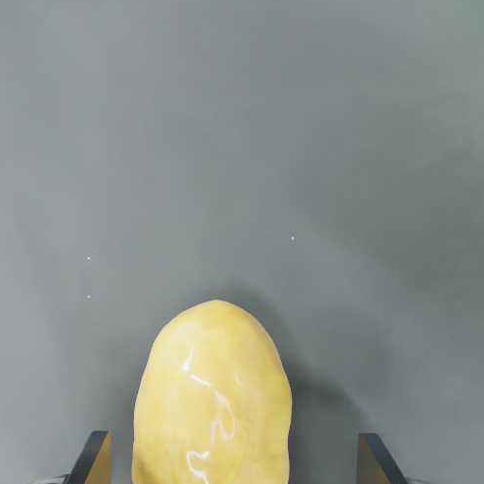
sideways alignment to the spot at pixel x=114, y=162 ... Left by 59 millimeters.
fingertips to the spot at pixel x=277, y=77 along approach axis ... 124 millimeters.
fingers to the spot at pixel x=114, y=162 forward along the tool axis ... 100 millimeters.
the spot at pixel x=277, y=77 side relative to gripper (left/right) ... Right.
